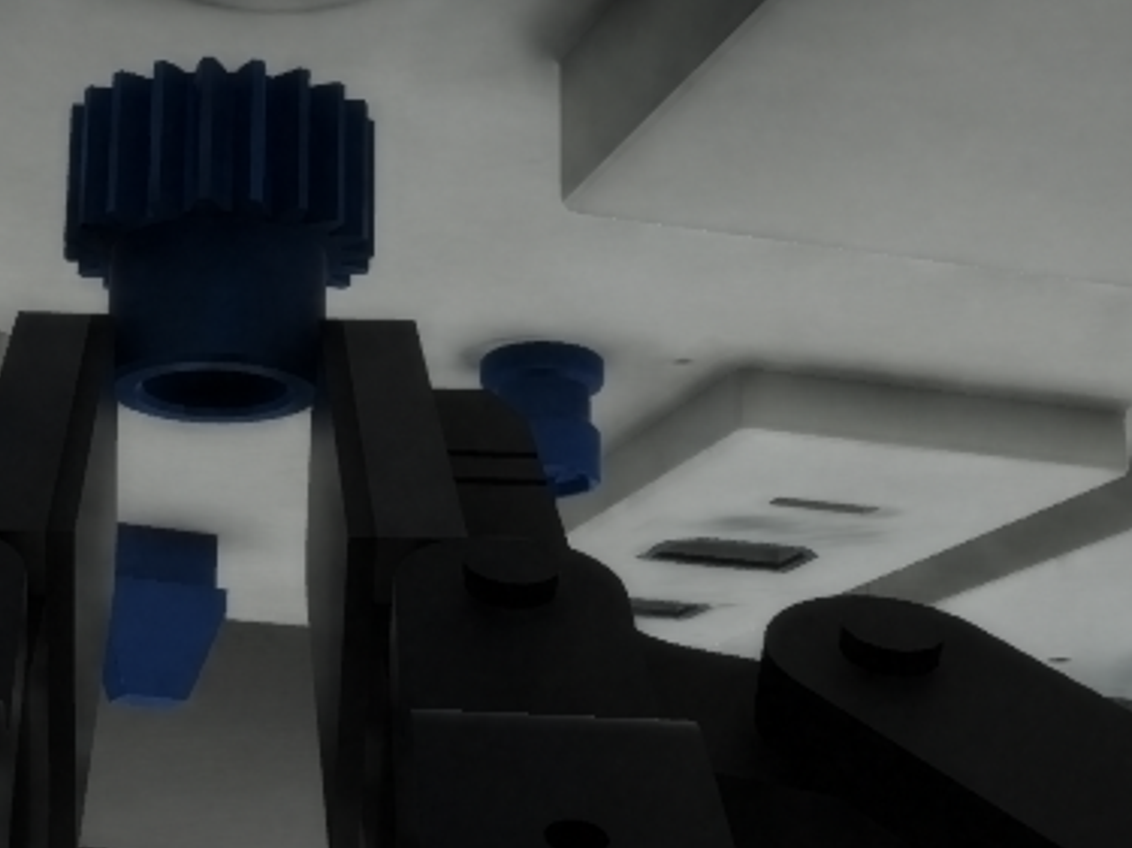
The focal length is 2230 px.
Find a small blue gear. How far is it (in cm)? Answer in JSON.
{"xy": [188, 251], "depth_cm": 15.2}
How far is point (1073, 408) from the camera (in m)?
0.26
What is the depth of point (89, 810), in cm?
74.2
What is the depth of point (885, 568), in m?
0.31
